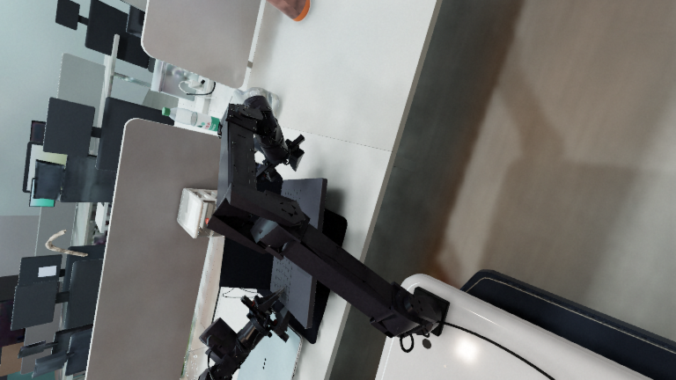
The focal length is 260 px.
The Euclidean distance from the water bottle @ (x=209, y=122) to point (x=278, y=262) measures 64.7 cm.
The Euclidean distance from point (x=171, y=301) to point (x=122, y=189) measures 49.6 cm.
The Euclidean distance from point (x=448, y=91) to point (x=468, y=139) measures 26.5 cm.
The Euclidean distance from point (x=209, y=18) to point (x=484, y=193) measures 123.7 cm.
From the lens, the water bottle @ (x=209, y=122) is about 105.1 cm away.
